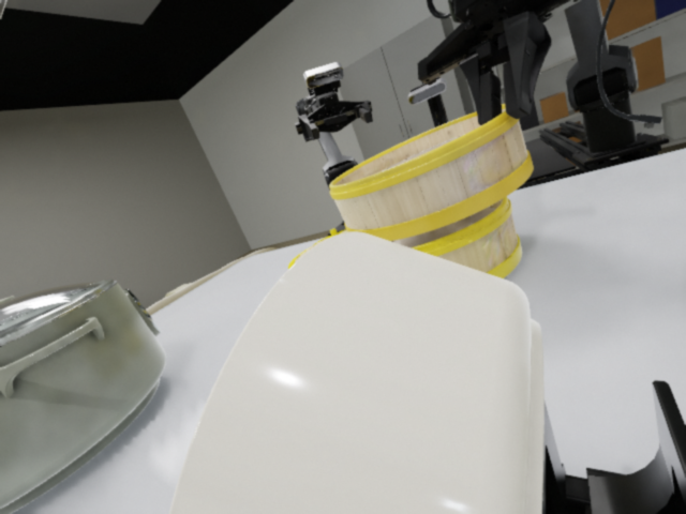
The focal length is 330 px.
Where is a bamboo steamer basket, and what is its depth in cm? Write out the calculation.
Location: (428, 201)
Opposite edges: (343, 218), (523, 141)
Size in pixels = √((523 - 343)² + (218 - 141)²) = 196 px
Physical size ≈ 18.5 cm
Depth = focal length · physical size / size in pixels = 330 · 18.5 / 196 = 31.1 cm
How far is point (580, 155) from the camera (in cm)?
68.9
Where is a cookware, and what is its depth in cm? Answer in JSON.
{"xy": [18, 312], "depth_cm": 29.0}
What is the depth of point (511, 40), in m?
0.265
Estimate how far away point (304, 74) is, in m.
0.652
